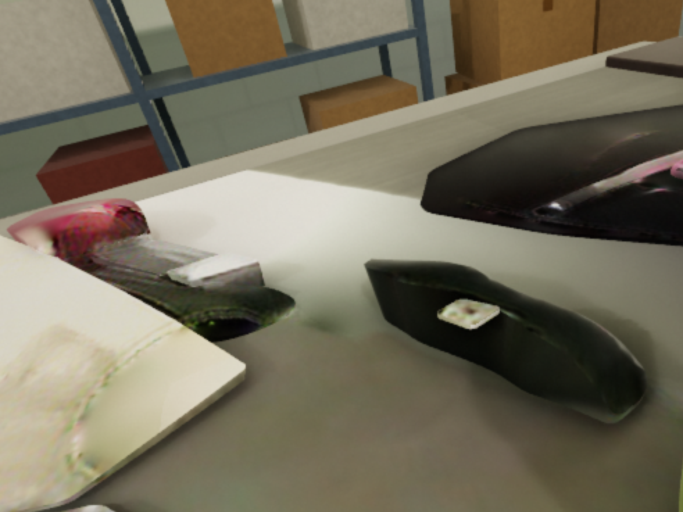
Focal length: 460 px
Estimate the extra distance from the camera to the cream sheet at pixel (43, 373) compared with the black pouch at pixel (451, 294). Measure in mm. Just the number.
51
Estimate the extra distance from the camera to the spot at (124, 361) compared with the spot at (599, 387). Measure in mm. Just the number.
74
Estimate the extra distance from the camera to the spot at (211, 254) compared with the spot at (662, 236). Measure in mm. Just the number.
72
Estimate the extra distance from the camera to the spot at (657, 79) compared with the spot at (660, 443). Measure in mm. Just the number.
281
From the camera, how far is the spot at (589, 450)? Measure in mm. Just the number.
136
Please compute the straight-line distance between the black pouch at pixel (451, 294) and the cream sheet at pixel (43, 373). Measure in mm. Just the number.
175
